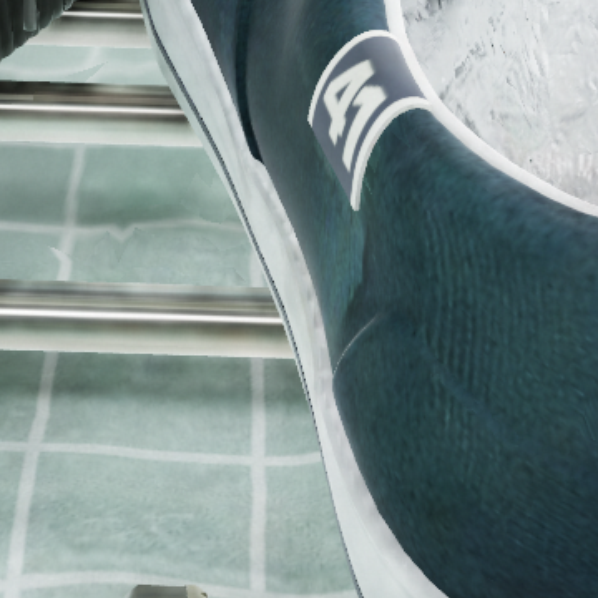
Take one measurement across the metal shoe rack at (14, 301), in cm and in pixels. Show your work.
Real size: about 1.1 cm
Edges: (63, 350), (65, 281)
Size in the image = sqrt((65 - 63)^2 + (350 - 281)^2) = 69 px
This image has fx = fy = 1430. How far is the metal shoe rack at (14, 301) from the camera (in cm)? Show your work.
Distance = focal length * real size / size in the image = 1430 * 1.1 / 69 = 22.8 cm
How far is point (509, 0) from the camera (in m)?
0.210
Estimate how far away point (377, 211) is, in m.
0.154
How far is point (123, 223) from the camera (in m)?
0.363
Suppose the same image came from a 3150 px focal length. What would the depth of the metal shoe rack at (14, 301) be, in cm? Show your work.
Distance = focal length * real size / size in the image = 3150 * 1.1 / 69 = 50.2 cm
